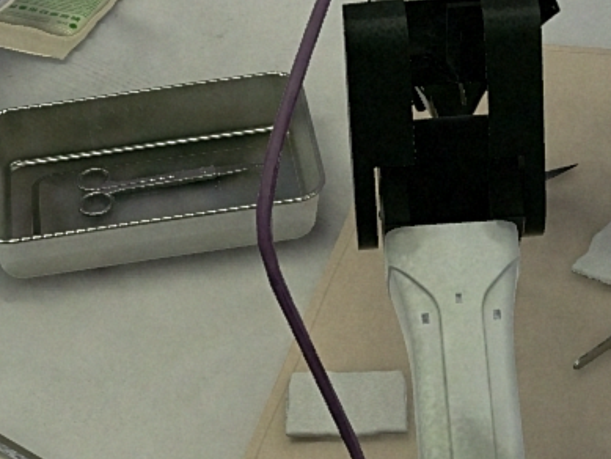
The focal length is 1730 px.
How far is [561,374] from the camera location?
107.6cm

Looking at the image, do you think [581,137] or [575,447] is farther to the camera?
[581,137]

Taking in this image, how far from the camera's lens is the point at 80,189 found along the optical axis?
124.8cm

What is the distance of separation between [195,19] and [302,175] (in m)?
0.24

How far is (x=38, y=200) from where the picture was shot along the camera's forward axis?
4.092ft

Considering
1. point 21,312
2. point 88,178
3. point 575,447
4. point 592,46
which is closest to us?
point 575,447

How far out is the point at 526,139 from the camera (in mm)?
813

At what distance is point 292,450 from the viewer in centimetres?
104.2

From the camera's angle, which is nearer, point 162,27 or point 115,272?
point 115,272

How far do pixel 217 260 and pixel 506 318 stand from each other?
0.42 metres

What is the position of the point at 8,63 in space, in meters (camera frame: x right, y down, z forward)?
(-0.239, -0.133, 1.397)

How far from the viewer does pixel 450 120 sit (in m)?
0.84

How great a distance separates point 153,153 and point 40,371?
23.3cm

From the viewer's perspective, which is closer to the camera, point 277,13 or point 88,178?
point 88,178

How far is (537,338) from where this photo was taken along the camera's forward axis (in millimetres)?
1102

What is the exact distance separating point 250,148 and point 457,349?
1.684 feet

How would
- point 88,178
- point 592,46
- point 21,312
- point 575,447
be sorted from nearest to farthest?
point 575,447 → point 21,312 → point 88,178 → point 592,46

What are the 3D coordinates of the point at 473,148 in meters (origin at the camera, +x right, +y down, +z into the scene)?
(0.080, -0.038, 0.826)

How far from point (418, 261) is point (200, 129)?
51.2 cm

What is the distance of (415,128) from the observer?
83.7 cm

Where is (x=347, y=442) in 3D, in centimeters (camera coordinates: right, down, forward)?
(1.8, 9.0, 73.5)

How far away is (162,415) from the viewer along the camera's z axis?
3.528ft
